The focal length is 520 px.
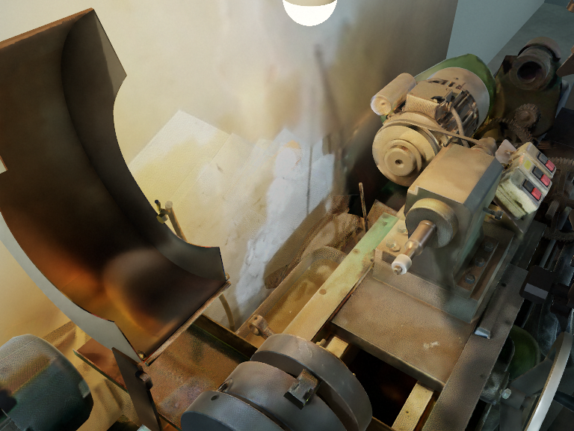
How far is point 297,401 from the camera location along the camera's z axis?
49.1 cm

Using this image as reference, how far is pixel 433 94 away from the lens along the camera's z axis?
0.98m

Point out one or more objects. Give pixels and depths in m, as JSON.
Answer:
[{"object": "curved chuck guard", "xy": [102, 260], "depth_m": 0.719}, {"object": "large silver handwheel", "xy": [519, 410], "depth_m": 0.895}]

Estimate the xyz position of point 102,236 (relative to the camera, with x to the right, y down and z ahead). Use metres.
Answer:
(-0.259, 0.029, 0.731)

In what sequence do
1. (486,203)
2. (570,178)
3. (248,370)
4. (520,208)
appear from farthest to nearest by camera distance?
(570,178)
(520,208)
(486,203)
(248,370)

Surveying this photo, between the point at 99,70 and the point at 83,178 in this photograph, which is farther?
the point at 83,178

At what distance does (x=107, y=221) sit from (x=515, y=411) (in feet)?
2.44

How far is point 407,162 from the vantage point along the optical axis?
977 millimetres

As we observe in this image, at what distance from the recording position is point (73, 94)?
65.2 centimetres

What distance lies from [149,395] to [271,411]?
228mm

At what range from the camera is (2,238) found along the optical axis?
24.65 inches

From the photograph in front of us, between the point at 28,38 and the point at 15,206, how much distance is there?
9.07 inches

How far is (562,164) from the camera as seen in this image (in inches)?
51.56

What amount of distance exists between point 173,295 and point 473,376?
1.549 ft

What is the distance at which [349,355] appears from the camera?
1.02 meters

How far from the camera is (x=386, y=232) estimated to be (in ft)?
3.42

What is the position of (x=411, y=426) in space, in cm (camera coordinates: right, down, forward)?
(18.8, 31.9, 78.7)

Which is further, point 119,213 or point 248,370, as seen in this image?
point 119,213
